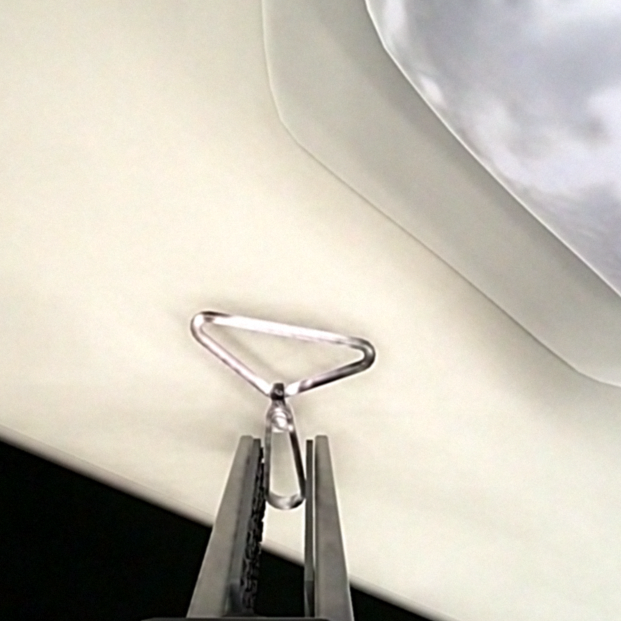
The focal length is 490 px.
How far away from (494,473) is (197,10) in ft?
0.54

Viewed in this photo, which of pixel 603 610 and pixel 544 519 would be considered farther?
pixel 603 610

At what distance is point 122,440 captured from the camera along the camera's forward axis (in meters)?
0.16

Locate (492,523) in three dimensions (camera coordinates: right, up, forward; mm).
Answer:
(72, -85, 186)

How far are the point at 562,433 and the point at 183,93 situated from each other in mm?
153

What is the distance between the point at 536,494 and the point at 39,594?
74.37 inches

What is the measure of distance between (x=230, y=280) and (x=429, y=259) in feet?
0.18

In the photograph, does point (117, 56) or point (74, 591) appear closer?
point (117, 56)

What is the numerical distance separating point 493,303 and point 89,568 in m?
1.72

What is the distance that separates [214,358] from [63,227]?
53 mm

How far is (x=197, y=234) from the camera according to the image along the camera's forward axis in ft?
0.42

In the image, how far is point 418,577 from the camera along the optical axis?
20.5 centimetres

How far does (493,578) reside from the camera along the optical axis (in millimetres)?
205

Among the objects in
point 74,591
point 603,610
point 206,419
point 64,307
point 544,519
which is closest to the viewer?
point 64,307

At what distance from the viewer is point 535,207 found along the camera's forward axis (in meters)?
0.09

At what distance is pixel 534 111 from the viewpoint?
6.9 cm

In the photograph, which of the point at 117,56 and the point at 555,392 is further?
the point at 555,392

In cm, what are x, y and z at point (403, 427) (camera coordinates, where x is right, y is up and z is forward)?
(3.1, -4.0, 16.1)

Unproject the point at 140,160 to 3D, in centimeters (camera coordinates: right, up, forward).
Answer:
(-4.0, 3.5, 12.0)

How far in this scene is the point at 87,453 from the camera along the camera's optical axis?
0.17 meters

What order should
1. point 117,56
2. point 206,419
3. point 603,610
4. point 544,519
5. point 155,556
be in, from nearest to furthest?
1. point 117,56
2. point 206,419
3. point 544,519
4. point 603,610
5. point 155,556

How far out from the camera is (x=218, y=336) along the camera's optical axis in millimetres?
144

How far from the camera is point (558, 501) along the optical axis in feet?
0.59
